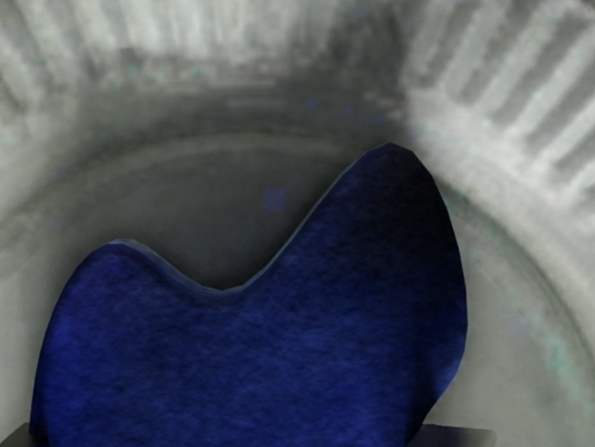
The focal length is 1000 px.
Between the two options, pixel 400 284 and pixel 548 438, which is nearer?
pixel 400 284

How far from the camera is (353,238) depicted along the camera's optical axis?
6.44 inches

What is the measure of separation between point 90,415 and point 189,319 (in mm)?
23

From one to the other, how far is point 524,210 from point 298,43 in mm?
53

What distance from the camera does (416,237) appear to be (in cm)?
16.4

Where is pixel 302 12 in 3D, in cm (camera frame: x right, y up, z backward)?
(0.1, 3.8, -17.9)

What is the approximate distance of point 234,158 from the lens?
0.617 ft

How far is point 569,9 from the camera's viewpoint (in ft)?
0.57

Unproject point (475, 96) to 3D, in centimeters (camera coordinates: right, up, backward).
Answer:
(3.2, 2.3, -18.3)

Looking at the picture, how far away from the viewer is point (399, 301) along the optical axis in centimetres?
16.4

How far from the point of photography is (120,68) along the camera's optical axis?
7.15 inches

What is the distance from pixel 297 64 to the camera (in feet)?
0.60

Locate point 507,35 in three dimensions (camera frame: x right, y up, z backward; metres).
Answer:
(0.037, 0.033, -0.177)

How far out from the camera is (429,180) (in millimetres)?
164

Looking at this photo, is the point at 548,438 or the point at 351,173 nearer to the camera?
the point at 351,173

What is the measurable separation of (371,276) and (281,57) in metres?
0.05

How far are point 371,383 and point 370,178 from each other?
34mm

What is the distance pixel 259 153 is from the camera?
0.19 meters

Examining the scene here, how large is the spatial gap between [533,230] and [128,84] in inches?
3.19

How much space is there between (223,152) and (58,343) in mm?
48
